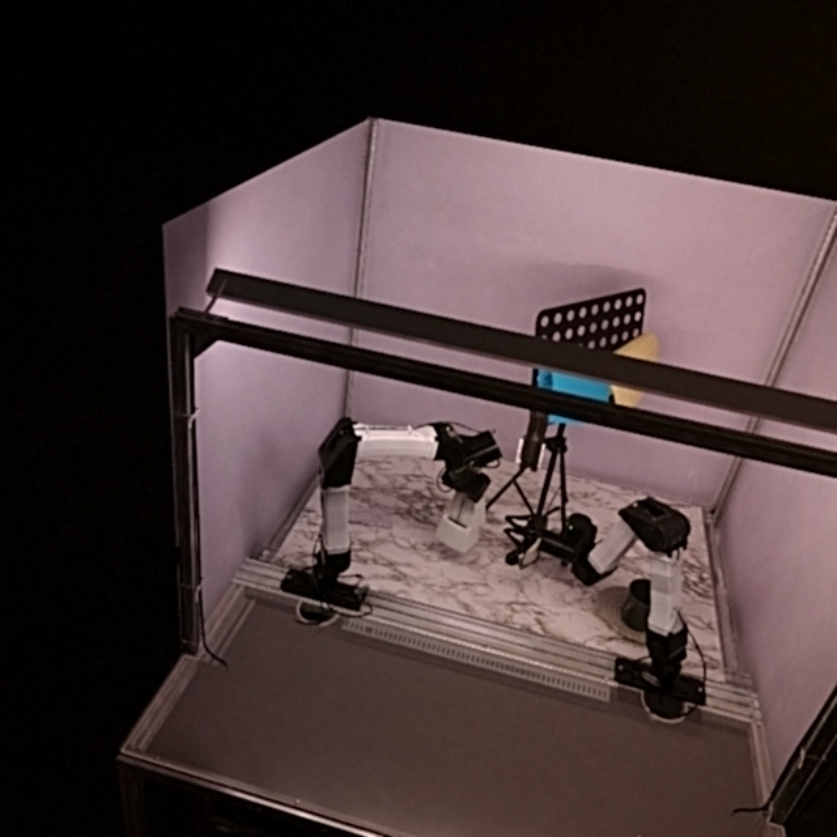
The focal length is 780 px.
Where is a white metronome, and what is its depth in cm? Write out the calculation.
Pixel: (466, 530)
Opposite edges: (446, 511), (483, 530)
Span in pixels = sqrt((483 - 446)**2 + (530 - 511)**2) = 42 px
Real span ~ 10.9 cm
Distance from the camera = focal length * real span / span in pixels = 780 * 10.9 / 42 = 202.4 cm
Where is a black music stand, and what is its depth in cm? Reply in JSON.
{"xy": [551, 328], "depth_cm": 177.4}
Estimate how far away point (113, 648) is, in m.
2.595
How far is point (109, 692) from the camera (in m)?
2.447
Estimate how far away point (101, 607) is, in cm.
273.7
